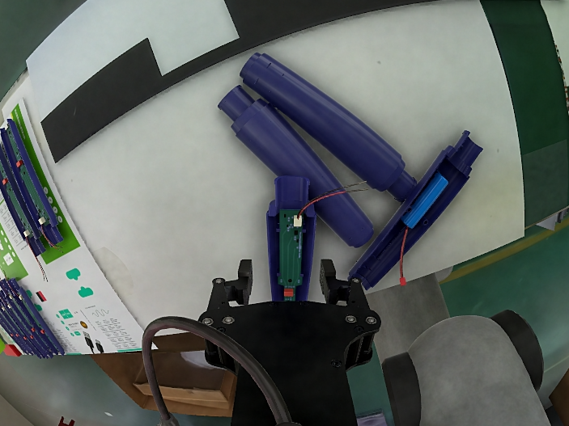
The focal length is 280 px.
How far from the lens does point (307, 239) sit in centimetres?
23.8

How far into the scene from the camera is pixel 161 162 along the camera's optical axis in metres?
0.24

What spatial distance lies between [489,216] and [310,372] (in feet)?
0.80

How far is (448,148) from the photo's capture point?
0.20 m

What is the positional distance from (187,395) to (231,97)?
3.408 ft

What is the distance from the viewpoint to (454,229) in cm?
24.1

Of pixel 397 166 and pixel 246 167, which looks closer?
pixel 397 166

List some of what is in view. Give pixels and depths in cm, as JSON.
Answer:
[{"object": "battery shell", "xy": [372, 271], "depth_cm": 25.5}, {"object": "purple shell", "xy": [288, 213], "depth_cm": 22.3}]

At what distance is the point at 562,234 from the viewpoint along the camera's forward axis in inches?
39.10

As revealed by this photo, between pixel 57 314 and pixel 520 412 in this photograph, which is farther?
pixel 57 314

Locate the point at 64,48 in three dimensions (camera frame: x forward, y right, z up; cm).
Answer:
(19.4, -22.6, 17.1)

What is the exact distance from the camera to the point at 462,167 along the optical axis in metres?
0.21

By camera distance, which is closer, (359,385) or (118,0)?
(118,0)

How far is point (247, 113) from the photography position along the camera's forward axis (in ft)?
0.66

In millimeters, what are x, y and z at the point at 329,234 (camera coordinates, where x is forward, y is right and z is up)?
(252, 40, -20)

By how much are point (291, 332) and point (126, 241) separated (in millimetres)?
230

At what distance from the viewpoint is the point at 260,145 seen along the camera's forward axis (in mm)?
209

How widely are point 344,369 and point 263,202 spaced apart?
16.7 centimetres
